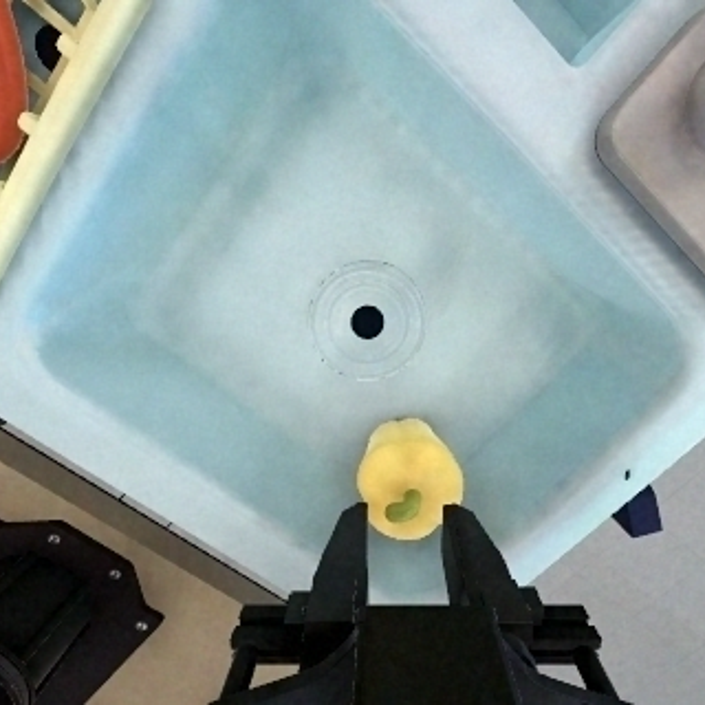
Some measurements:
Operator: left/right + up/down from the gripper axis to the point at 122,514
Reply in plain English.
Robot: Go 21.3 cm left and 9.5 cm down.
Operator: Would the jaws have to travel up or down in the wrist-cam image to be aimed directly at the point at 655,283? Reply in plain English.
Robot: Up.
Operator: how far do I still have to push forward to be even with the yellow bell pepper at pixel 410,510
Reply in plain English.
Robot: 0.6 cm from the fingertips.
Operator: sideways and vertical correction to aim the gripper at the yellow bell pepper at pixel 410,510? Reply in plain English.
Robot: It needs 0.3 cm right and 0.3 cm up.
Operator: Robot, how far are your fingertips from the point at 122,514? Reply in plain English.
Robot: Something like 26.2 cm.
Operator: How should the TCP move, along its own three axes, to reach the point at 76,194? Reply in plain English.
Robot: You'd move 10.7 cm left, 12.2 cm up and 0.7 cm forward.
